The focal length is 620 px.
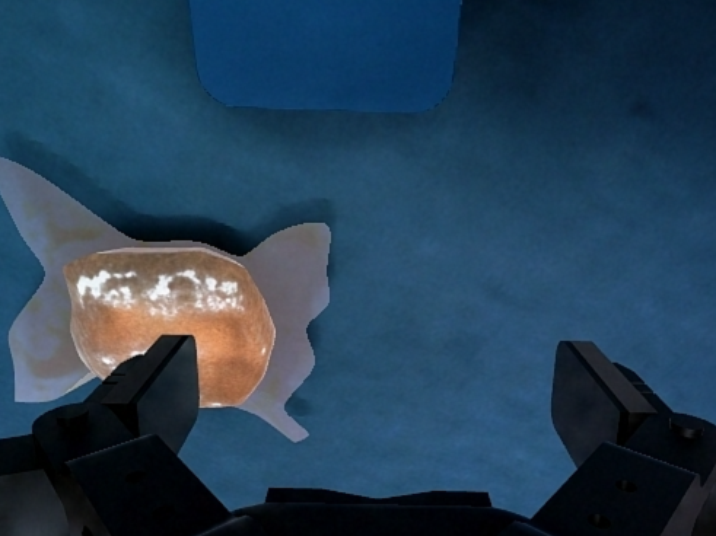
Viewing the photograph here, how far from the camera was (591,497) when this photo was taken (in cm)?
7.4

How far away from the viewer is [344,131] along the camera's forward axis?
209mm

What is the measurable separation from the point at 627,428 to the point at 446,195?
0.126 m

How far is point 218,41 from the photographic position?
0.466ft

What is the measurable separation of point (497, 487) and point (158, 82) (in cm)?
23.9

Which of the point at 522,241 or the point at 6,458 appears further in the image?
the point at 522,241

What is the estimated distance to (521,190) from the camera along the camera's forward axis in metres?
0.219

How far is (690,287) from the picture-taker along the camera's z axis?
23.9cm

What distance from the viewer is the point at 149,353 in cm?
13.1

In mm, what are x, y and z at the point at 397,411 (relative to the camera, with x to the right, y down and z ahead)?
(18, 65, 278)

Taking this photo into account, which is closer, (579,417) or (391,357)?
(579,417)

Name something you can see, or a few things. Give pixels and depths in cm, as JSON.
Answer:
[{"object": "wrapped orange brown bread", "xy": [98, 310], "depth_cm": 22.0}]

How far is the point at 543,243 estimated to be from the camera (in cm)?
23.0

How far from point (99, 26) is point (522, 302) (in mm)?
179

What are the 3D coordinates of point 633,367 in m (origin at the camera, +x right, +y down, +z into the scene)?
(0.117, 0.042, 0.261)

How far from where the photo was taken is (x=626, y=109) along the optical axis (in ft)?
0.665

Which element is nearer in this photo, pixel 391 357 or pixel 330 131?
pixel 330 131

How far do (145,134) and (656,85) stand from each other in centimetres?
17.1
